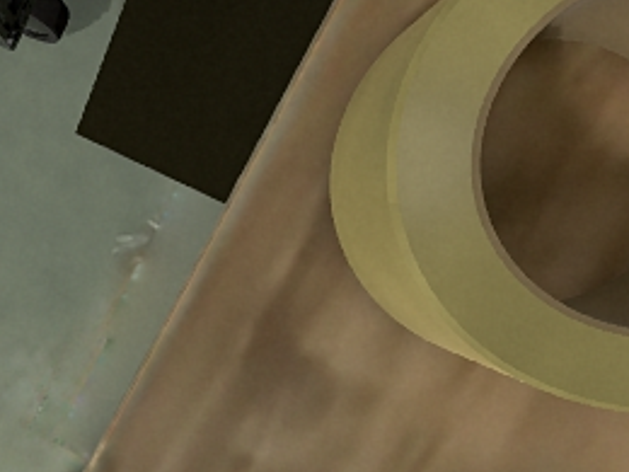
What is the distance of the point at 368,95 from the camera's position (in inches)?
6.66

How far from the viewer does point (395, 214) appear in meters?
0.14

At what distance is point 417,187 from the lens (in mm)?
145

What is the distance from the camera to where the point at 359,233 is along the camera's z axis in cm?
16.9

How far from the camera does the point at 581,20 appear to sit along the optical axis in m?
0.19

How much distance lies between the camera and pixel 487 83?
14.8cm

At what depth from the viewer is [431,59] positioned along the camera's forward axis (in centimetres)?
14.5

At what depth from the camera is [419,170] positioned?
145mm
